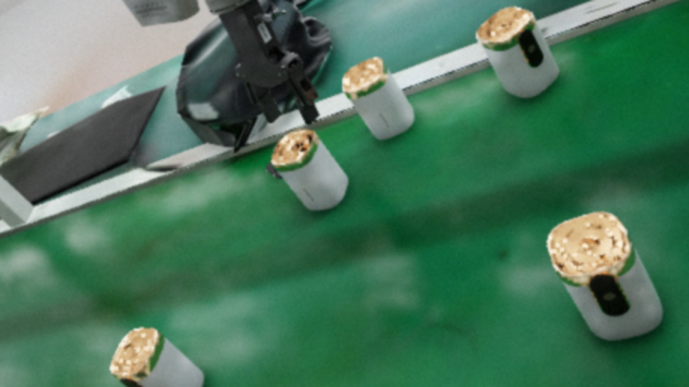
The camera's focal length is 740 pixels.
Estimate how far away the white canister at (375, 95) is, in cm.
80.4
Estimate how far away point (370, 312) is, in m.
0.641
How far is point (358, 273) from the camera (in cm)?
68.3
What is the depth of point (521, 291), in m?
0.569
